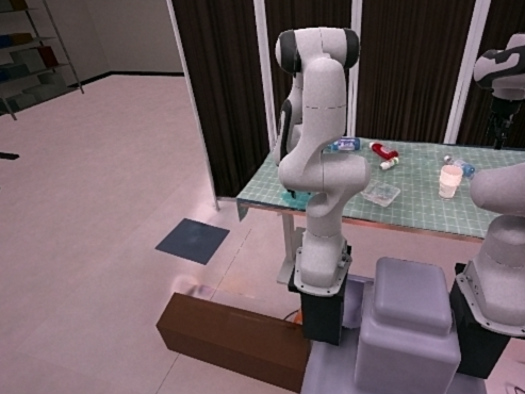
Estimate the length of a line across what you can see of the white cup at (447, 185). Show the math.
True size ≈ 14.3 cm
Endpoints: (443, 199), (454, 166)
Apparent size = √((454 − 443)² + (199 − 166)²) = 35 px
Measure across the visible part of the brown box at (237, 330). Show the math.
True size ≈ 27.4 cm
Endpoints: (225, 368), (244, 310)
Apparent size = √((244 − 225)² + (368 − 310)²) = 61 px
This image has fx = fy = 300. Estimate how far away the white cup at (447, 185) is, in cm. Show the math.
Distance = focal length × true size / apparent size = 300 × 14.3 / 35 = 122.6 cm
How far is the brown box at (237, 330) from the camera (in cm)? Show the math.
Distance = focal length × true size / apparent size = 300 × 27.4 / 61 = 134.8 cm
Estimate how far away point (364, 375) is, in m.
0.95
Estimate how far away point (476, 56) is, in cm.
162.1
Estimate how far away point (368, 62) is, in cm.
187.2
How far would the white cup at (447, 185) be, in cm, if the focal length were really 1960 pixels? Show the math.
Distance = focal length × true size / apparent size = 1960 × 14.3 / 35 = 800.8 cm
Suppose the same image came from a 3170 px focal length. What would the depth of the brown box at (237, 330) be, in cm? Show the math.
Distance = focal length × true size / apparent size = 3170 × 27.4 / 61 = 1423.9 cm
